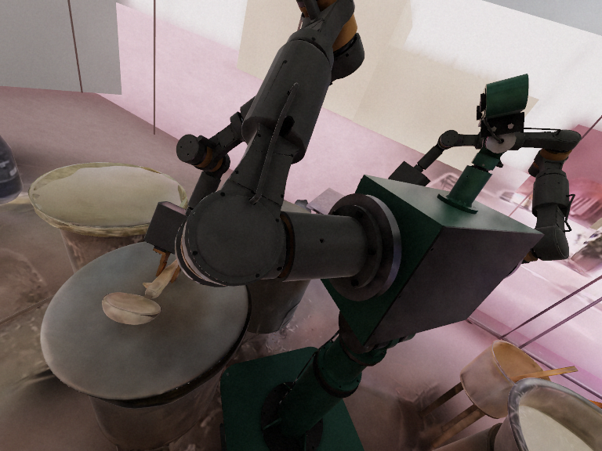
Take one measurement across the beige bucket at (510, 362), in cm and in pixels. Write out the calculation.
Physical size ≈ 33.5 cm
Opposite edges: (475, 404), (519, 349)
Apparent size = √((519 - 475)² + (404 - 349)²) = 70 px
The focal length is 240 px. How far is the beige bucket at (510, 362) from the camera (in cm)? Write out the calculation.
Distance = focal length · physical size / apparent size = 240 · 33.5 / 70 = 114.9 cm
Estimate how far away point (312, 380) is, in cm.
69.2
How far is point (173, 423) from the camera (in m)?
0.615
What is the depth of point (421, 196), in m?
0.394
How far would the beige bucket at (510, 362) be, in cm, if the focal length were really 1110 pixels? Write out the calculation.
Distance = focal length · physical size / apparent size = 1110 · 33.5 / 70 = 531.2 cm
